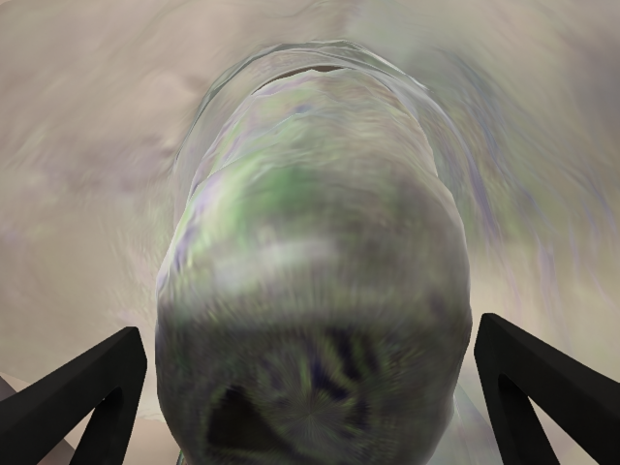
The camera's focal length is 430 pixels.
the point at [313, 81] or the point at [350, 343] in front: the point at [350, 343]
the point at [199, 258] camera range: 2.8 in
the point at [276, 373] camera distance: 3.2 in
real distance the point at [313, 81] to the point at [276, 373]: 3.3 in
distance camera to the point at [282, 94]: 4.6 in
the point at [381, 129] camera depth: 3.6 in
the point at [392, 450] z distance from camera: 3.9 in
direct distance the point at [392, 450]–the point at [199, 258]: 2.5 in
